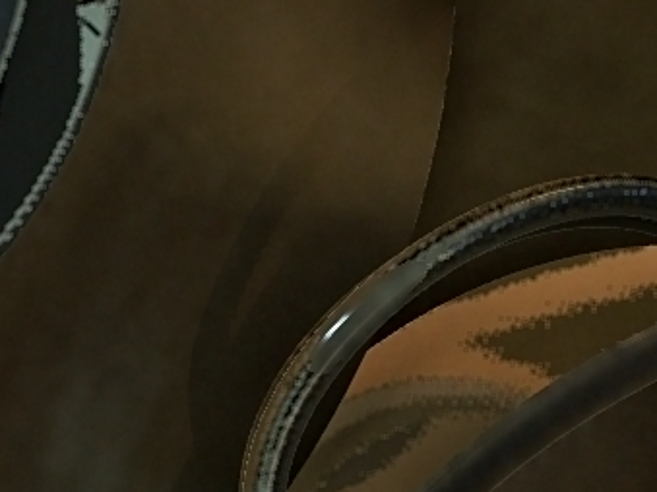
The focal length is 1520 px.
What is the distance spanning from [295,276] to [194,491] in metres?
0.04

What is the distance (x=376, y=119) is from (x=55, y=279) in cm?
6.3

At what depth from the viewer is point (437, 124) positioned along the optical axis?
0.826 ft

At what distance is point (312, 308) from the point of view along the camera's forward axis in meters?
0.24

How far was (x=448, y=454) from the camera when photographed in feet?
0.70

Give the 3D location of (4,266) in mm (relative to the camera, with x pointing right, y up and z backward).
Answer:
(-42, -3, -198)

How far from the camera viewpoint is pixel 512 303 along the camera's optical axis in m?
0.26

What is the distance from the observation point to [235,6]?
0.22 meters

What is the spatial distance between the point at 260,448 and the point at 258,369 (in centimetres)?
3.4

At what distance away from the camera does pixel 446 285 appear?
0.930 ft

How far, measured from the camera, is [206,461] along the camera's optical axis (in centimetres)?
22.9

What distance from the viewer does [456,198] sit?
0.28 metres

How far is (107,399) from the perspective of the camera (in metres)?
0.21

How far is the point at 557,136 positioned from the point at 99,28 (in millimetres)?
111

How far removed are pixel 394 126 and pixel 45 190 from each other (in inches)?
2.61

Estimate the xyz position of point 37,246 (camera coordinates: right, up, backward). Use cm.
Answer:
(-3.8, 0.0, -20.1)

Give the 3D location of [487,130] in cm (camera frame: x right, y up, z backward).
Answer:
(2.9, 2.1, -28.2)
